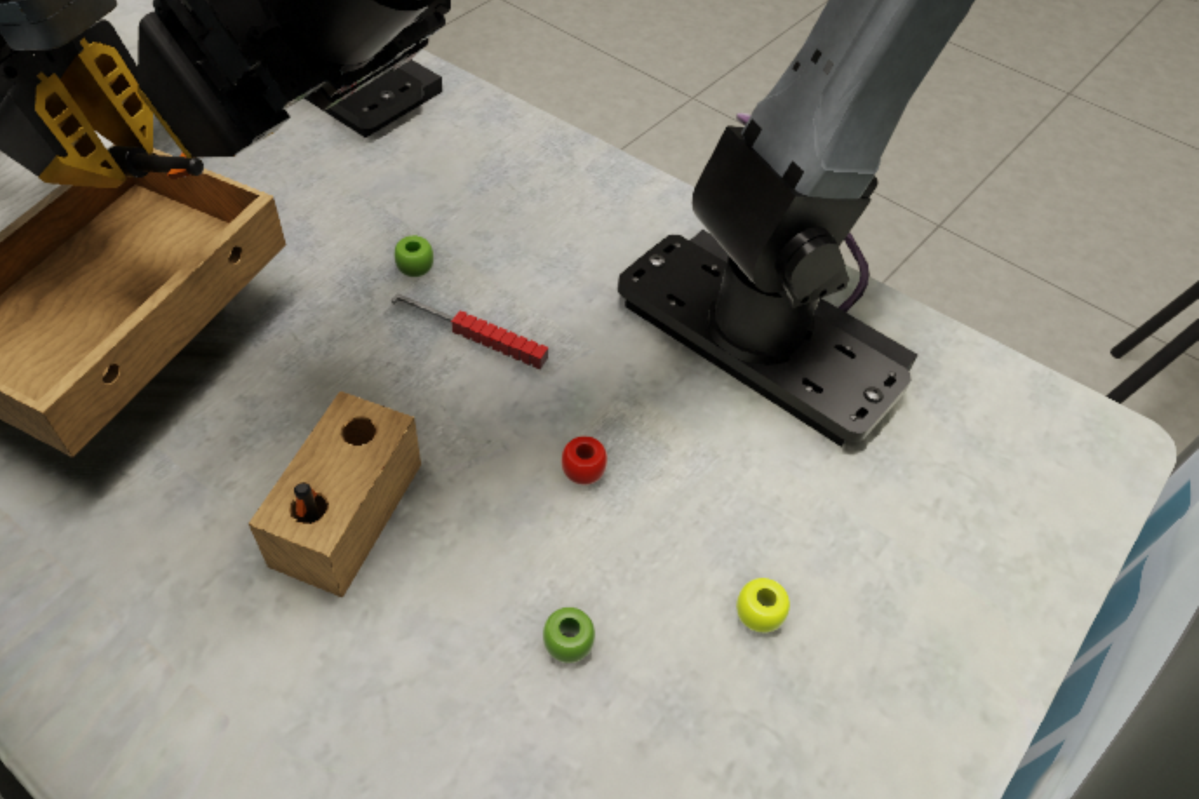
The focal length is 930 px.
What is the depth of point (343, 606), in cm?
53.1
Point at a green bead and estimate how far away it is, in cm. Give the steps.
Location: (559, 627)
Edges: (569, 607), (569, 662)
Size in the image = 662 - 607 = 55 px
True size ≈ 2.9 cm
Distance from the camera = focal length × true size / size in the image = 930 × 2.9 / 55 = 49.0 cm
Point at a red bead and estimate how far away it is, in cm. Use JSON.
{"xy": [582, 453], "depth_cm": 58.4}
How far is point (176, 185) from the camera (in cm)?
63.5
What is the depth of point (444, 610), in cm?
53.1
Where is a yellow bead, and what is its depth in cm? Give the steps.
Location: (768, 597)
Edges: (736, 604), (790, 604)
Size in the image = 790 - 736 = 54 px
True size ≈ 2.9 cm
Distance from the camera = focal length × true size / size in the image = 930 × 2.9 / 54 = 49.9 cm
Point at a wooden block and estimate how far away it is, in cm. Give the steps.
Location: (364, 458)
Edges: (287, 575), (386, 407)
Size in the image = √((386 - 287)² + (575 - 407)²) = 195 px
True size ≈ 11.1 cm
Distance from the camera = focal length × true size / size in the image = 930 × 11.1 / 195 = 52.9 cm
